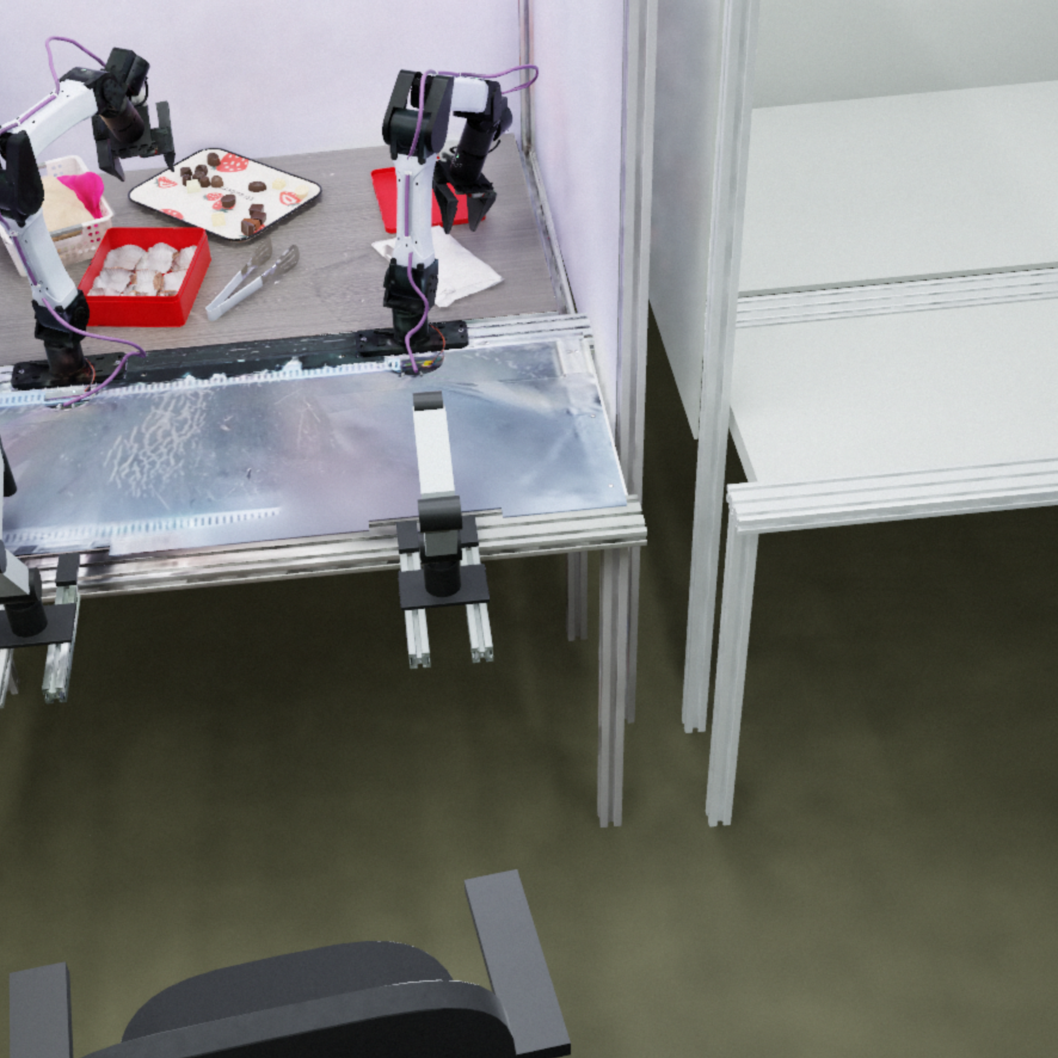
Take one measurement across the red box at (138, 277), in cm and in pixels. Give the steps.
True size ≈ 22.5 cm
Opposite edges: (82, 277), (203, 277)
Apparent size = 203 − 82 = 121 px
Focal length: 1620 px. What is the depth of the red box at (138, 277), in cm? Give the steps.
Depth = focal length × true size / apparent size = 1620 × 22.5 / 121 = 301.2 cm
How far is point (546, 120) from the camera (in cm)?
322.7
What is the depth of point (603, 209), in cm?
258.7
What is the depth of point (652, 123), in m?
2.337
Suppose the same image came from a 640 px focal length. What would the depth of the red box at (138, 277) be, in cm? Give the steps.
Depth = focal length × true size / apparent size = 640 × 22.5 / 121 = 119.0 cm
